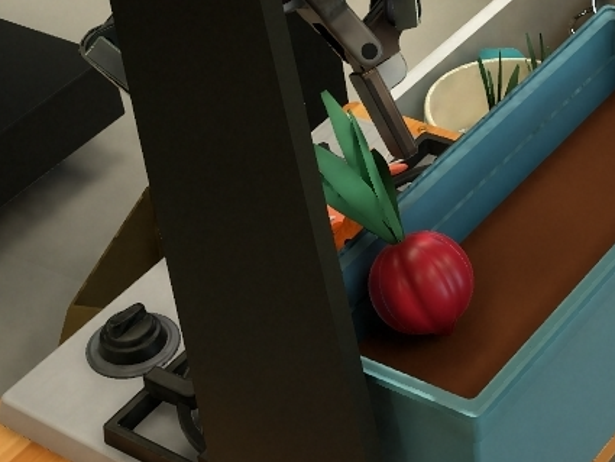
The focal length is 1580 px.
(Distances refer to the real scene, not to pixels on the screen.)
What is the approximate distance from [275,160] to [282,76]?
3.3 cm

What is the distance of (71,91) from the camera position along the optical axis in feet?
6.244

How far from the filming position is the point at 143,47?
510mm

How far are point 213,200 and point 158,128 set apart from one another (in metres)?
0.031

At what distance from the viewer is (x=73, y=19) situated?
7.592ft

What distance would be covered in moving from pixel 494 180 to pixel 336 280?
18.2 centimetres

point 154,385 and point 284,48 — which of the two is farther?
point 154,385

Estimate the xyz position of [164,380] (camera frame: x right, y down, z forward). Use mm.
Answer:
(-71, 74, 782)

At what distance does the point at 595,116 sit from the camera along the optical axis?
0.732 meters

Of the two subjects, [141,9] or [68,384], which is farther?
[68,384]

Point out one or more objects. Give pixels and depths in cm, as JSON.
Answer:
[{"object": "red radish", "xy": [414, 277], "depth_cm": 60.3}]

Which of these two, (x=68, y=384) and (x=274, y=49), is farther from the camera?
(x=68, y=384)

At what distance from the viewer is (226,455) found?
0.636m

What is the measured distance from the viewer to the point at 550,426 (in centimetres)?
61.9

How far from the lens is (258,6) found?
46.2 cm

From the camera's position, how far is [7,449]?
81.0cm

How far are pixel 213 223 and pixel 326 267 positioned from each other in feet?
0.156

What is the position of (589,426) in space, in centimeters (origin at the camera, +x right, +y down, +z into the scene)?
(11.8, 8.2, 65.7)
